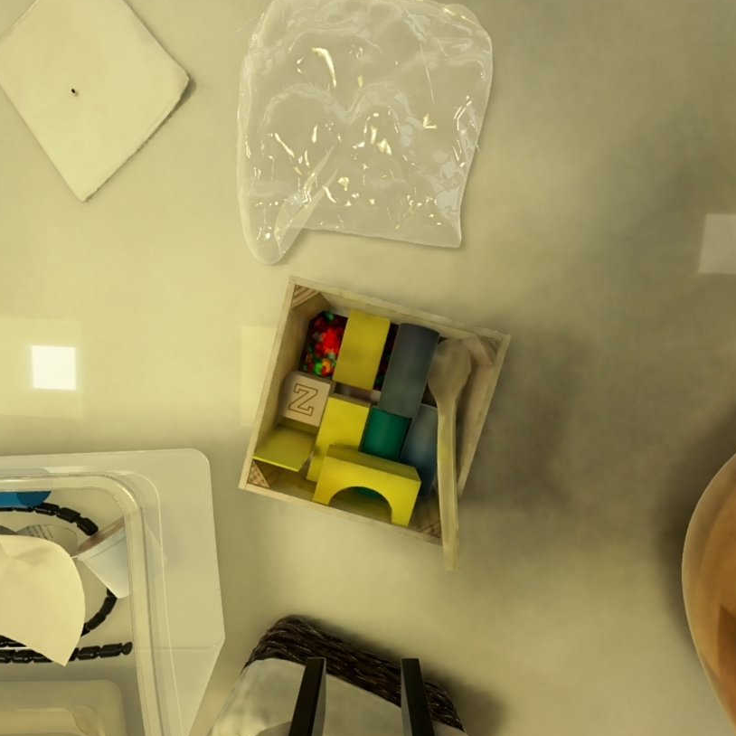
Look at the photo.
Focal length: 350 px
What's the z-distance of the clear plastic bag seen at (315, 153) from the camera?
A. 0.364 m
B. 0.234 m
B
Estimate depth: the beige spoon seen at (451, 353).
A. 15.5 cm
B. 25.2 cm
B
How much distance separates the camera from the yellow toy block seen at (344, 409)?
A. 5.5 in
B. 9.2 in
B
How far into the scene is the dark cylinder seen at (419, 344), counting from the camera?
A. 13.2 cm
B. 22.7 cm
B
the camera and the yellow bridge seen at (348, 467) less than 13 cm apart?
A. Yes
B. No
B
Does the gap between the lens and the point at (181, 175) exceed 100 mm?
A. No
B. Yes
B
